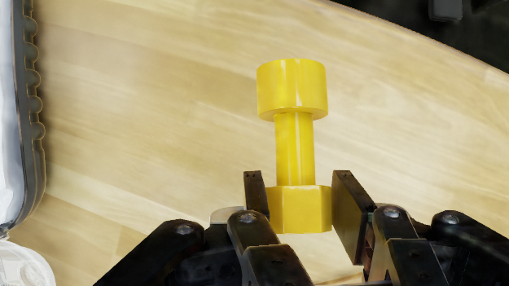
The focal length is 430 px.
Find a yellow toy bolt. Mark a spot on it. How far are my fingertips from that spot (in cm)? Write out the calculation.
Where the fingertips would meet: pixel (295, 191), depth ≈ 16.9 cm
Yellow toy bolt: pixel (296, 196), depth ≈ 15.4 cm
Forward = object depth - fingertip depth = 15.4 - 16.9 = -1.5 cm
Right of the fingertips ≈ -0.3 cm
Down from the fingertips ≈ 0.2 cm
Total distance = sqrt(forward^2 + right^2 + down^2) = sqrt((-1.5)^2 + (-0.3)^2 + 0.2^2) = 1.5 cm
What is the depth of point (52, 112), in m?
0.322
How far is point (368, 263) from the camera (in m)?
0.129
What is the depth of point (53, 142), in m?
0.327
